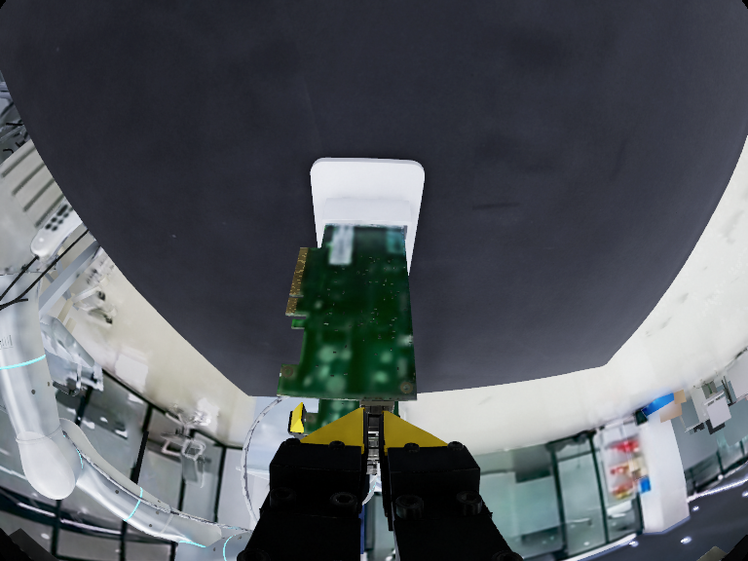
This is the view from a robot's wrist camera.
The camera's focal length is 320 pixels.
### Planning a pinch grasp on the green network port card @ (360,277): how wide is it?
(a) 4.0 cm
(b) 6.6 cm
(b)

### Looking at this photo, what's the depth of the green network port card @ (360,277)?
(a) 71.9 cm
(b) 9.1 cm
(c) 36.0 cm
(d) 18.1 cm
(d)

